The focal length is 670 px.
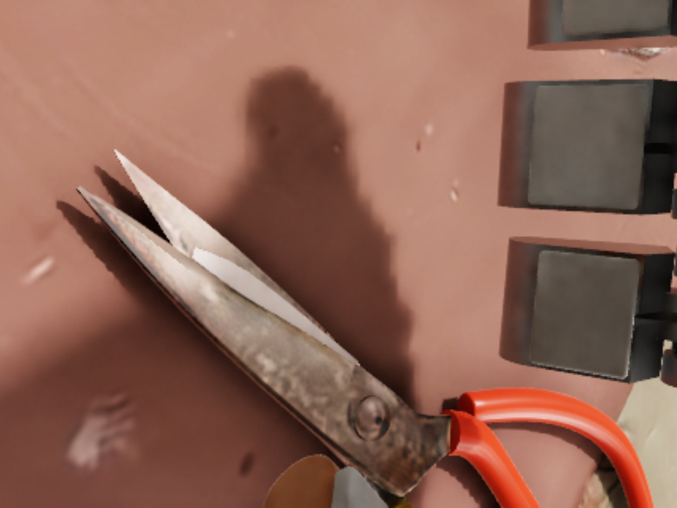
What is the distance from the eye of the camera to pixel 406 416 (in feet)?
0.587

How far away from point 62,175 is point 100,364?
42 millimetres

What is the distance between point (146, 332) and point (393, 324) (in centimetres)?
7.2

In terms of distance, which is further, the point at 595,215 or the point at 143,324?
the point at 595,215

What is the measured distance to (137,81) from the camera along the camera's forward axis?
0.160 metres

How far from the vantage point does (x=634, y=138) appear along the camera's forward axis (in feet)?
0.463

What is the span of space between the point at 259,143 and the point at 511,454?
0.123 metres

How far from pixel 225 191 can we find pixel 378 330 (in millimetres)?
58

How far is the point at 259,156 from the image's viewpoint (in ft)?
0.574

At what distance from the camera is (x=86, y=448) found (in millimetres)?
141

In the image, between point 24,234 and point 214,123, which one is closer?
point 24,234

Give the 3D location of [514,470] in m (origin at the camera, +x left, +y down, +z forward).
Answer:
(-0.052, 0.063, 0.197)

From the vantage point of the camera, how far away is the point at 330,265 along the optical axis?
0.602 feet

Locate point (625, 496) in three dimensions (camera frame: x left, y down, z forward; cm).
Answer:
(-10.1, 8.5, 23.8)

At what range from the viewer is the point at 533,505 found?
0.199 meters

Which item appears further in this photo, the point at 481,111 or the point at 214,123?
the point at 481,111

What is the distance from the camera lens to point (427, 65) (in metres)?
0.210
